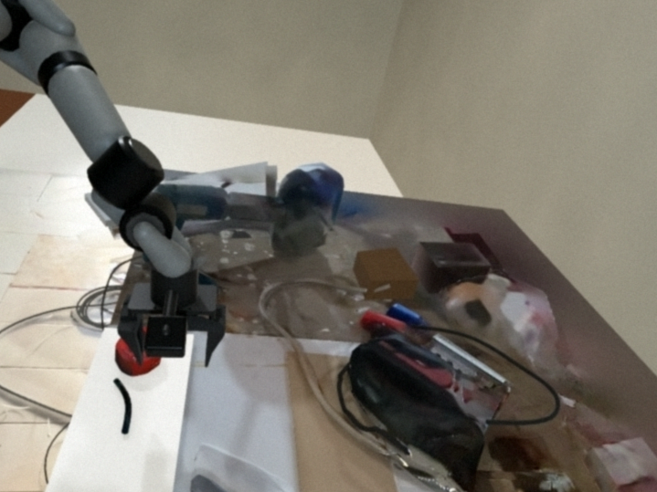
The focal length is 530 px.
[request] Which is farther away in this picture, the beige cord at (288, 337) or point (232, 214)? Use a full sentence.
[reply] In terms of distance to the camera, between the beige cord at (288, 337) and point (232, 214) the larger belongs to point (232, 214).
[request] Distance from point (92, 150) to point (144, 225)? Use inches. No need to be exact. Use a full sentence.
[reply] The 3D distance between point (144, 225) and point (92, 150) comes to 4 inches.
[request] Guess how far point (92, 150) is from the lens. Use inches. No need to be exact. Use a full sentence.
[reply] Point (92, 150) has a depth from the camera of 22 inches.
[request] Is it the case that point (169, 403) is closer to the camera than point (313, 359)?
[reply] yep
[request] point (144, 225) vs point (102, 392), which is further away
Use a full sentence.
[reply] Comparing point (144, 225) with point (102, 392), the object at greater depth is point (102, 392).
[request] What distance separates point (395, 403) from the camera? Use inches. No need to be exact. Use a full sentence.
[reply] In this image, the depth of point (395, 403) is roughly 29 inches.
[request] Measure how far point (169, 403) and the beige cord at (288, 337) are from each other. Use inches. No need to be exact. Use a full sentence.
[reply] The real-world distance between point (169, 403) and the beige cord at (288, 337) is approximately 9 inches.
